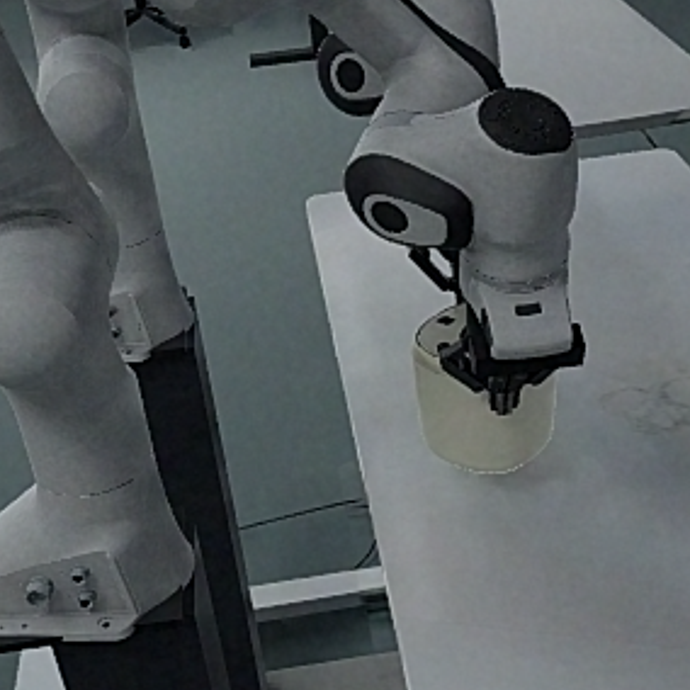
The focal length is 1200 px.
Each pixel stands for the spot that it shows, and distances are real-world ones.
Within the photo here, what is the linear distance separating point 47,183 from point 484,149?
359 millimetres

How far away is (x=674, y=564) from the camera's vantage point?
44.19 inches

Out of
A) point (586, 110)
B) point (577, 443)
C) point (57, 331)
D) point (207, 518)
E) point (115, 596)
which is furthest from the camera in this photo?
point (586, 110)

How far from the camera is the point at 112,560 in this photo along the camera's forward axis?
108.2 centimetres

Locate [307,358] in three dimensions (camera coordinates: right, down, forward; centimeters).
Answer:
(-9.5, 3.5, 304.2)

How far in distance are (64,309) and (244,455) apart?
182.2 cm

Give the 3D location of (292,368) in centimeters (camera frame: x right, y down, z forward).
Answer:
(-13.1, 5.9, 300.9)

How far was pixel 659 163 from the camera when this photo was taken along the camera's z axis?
1904 millimetres

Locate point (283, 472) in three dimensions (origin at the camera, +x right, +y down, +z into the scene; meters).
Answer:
(-0.137, 0.282, 2.640)

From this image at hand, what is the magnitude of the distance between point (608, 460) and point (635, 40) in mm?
1395

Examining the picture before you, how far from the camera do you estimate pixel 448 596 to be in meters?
1.115

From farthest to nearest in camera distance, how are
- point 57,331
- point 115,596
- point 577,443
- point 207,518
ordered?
point 207,518
point 577,443
point 115,596
point 57,331

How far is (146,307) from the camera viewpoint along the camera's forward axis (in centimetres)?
152.7

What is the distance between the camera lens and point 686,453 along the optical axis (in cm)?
126.7

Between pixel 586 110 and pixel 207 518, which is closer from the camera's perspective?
pixel 207 518

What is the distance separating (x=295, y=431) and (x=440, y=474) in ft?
4.963

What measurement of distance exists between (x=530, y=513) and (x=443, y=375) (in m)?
0.174

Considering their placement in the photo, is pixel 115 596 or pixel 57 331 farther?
pixel 115 596

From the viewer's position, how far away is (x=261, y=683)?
1909 millimetres

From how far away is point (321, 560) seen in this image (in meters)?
2.378

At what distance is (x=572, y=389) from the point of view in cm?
138.9

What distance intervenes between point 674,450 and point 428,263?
1.085 ft
